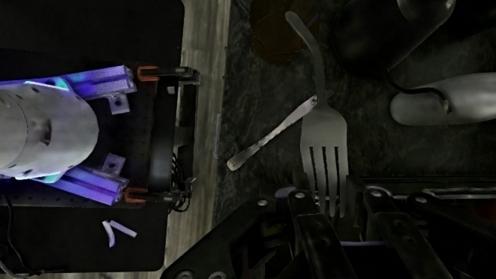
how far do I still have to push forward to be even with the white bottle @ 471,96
About 172 mm, forward only.
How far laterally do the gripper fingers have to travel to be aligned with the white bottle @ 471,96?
Around 221 mm right.
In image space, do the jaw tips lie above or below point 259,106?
The jaw tips appear below point 259,106 in the picture.
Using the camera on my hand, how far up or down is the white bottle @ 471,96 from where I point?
Estimate: 30 mm up.
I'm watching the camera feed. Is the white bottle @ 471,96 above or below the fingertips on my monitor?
The white bottle @ 471,96 appears above the fingertips in the image.
